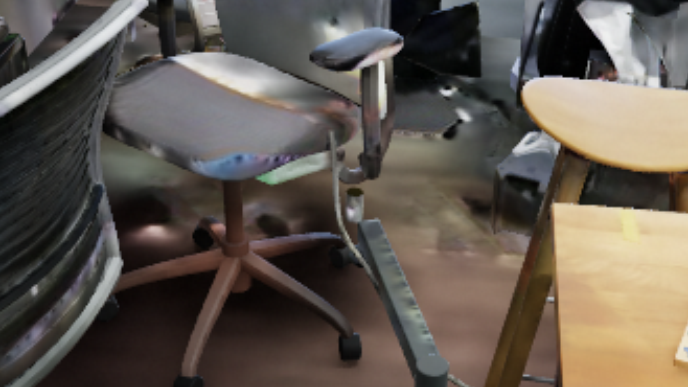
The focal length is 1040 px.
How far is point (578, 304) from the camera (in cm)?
138.9
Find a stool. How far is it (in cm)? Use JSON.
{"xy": [584, 126], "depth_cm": 175.0}
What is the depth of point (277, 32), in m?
2.460
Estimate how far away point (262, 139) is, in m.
2.100
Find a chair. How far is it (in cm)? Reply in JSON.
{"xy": [310, 67], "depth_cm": 247.4}
